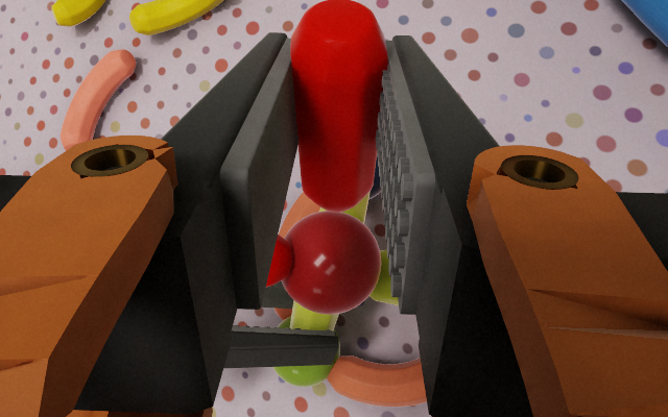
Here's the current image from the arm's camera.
### Looking at the image, how far left or right of the fingertips is the curved stick at 362,388? Tell me briefly.
Something like 0.4 in to the right.

